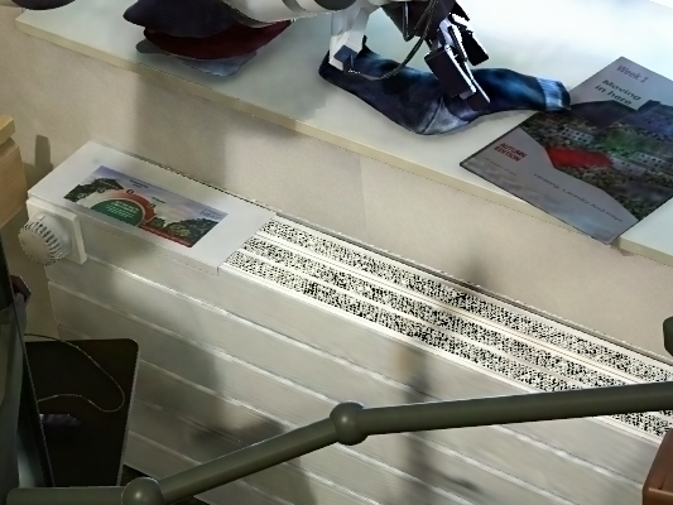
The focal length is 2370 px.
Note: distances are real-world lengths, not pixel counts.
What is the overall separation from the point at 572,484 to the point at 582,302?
0.675 feet

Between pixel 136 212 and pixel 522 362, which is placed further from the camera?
pixel 136 212

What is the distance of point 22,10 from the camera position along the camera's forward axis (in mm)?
3008

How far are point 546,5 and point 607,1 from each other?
0.249ft

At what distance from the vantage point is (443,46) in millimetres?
2637

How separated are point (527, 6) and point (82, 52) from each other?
1.819 feet

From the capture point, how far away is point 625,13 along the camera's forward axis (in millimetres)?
2897

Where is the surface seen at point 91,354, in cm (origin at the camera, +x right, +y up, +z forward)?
(-26.3, -10.9, 254.2)

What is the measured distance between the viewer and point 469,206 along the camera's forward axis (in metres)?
2.714

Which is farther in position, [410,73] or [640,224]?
[410,73]

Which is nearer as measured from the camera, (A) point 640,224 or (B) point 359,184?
(A) point 640,224

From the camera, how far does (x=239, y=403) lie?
298.7 centimetres

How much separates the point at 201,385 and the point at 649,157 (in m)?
0.690

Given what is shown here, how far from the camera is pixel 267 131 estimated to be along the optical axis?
2.854 meters

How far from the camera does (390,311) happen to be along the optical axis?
9.055 feet

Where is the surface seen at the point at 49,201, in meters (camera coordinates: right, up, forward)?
(-0.360, 0.064, 2.976)

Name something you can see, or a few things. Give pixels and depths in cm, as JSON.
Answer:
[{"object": "thermostat knob", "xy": [47, 248], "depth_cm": 295.6}, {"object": "printed magazine", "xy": [614, 160], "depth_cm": 266.6}]

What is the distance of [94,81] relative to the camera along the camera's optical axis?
300.2 centimetres
